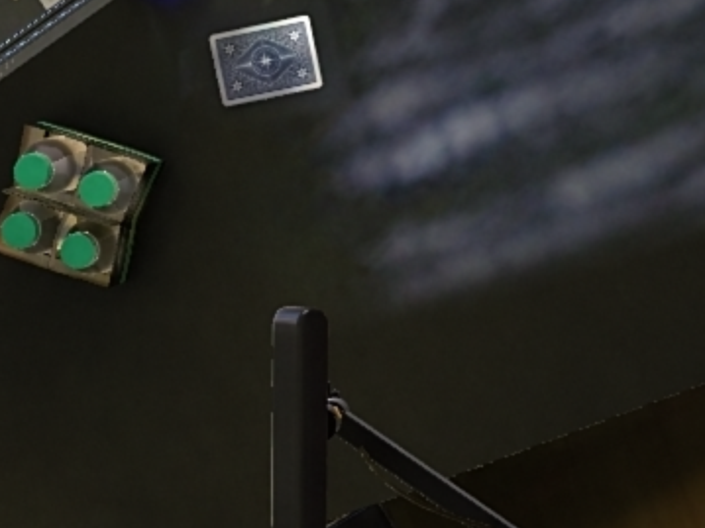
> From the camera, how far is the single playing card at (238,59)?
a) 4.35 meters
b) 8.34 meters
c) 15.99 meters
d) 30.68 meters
a)
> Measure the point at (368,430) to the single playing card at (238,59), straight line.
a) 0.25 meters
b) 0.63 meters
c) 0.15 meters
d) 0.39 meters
b)
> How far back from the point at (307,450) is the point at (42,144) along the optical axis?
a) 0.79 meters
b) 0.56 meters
b)
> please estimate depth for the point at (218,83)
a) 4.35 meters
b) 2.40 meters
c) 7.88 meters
a)
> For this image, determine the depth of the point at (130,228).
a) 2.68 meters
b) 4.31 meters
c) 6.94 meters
b)
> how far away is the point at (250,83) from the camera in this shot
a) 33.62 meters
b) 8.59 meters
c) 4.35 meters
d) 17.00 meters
c)
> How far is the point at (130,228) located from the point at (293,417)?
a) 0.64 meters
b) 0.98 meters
a)
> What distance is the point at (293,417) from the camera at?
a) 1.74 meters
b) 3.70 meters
b)
